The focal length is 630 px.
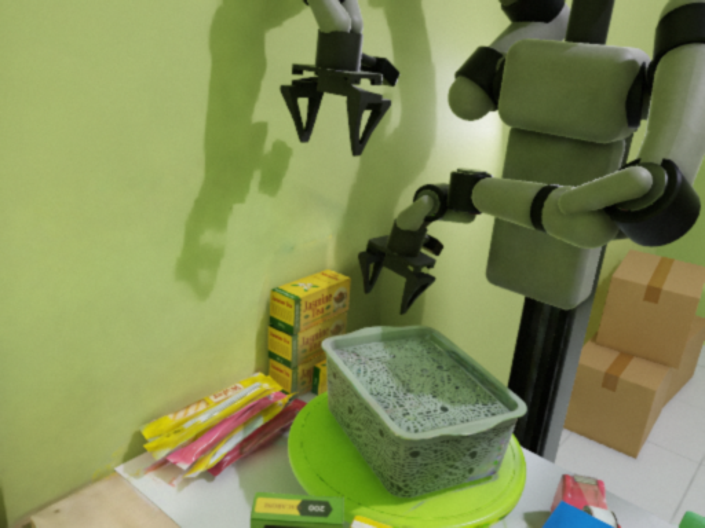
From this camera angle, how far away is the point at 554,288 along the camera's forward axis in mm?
1034

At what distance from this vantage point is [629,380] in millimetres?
2154

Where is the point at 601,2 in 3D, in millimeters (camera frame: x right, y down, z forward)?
(358, -377, 911)

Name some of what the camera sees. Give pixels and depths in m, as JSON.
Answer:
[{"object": "perforated plastic container", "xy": [453, 355], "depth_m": 0.886}, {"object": "tea box", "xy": [280, 338], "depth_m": 1.016}, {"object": "cardboard carton", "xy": [638, 296], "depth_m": 2.256}, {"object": "yellow wrapped wafer", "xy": [245, 431], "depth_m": 0.911}]

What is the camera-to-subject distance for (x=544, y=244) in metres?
1.027

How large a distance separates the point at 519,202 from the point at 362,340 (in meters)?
0.289

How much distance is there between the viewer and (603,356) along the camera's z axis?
2297mm

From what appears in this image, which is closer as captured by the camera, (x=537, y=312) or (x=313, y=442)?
(x=313, y=442)

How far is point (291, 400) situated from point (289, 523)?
444 millimetres

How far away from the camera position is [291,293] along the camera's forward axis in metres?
1.002

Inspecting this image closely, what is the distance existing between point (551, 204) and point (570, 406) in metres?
1.719

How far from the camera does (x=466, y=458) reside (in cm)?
75.0

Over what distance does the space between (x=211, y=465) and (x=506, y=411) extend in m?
0.394

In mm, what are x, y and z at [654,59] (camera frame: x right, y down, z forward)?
(373, -253, 782)

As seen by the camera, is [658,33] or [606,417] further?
[606,417]

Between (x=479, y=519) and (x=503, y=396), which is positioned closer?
(x=479, y=519)

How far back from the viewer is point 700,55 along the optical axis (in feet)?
2.398

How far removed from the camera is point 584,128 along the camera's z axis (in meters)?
0.916
